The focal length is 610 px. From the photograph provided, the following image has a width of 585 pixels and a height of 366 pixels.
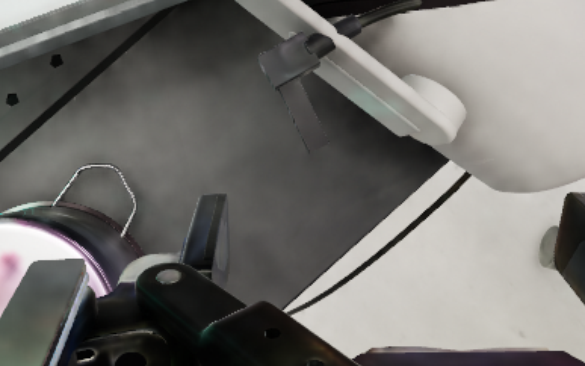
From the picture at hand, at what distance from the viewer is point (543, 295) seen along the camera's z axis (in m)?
1.00

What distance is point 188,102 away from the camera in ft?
0.92

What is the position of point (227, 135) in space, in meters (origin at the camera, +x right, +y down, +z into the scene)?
(-0.030, -0.022, 0.282)

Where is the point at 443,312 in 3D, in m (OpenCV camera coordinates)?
(0.242, 0.207, 0.986)

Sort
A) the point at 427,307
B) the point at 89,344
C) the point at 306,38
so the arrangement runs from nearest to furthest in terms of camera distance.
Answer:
the point at 89,344
the point at 306,38
the point at 427,307

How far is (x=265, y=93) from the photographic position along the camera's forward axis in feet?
0.93

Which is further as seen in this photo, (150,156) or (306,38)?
(150,156)

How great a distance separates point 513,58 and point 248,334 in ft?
0.47

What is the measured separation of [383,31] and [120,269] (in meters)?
0.13

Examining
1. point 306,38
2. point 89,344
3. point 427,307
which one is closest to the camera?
point 89,344

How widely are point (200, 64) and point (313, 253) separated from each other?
0.334 feet

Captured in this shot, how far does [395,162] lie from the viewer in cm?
28.7

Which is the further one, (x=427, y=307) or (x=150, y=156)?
(x=427, y=307)

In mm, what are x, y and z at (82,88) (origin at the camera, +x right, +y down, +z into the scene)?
(-95, -43, 276)

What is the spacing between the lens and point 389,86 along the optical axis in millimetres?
193

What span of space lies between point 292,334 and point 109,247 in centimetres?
17.2

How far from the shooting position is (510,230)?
999 millimetres

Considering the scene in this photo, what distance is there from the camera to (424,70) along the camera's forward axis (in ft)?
0.66

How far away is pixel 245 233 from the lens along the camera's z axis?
0.921 ft

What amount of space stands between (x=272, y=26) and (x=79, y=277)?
126 mm

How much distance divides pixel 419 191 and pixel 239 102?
74.6 cm

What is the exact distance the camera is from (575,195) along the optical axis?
0.15m
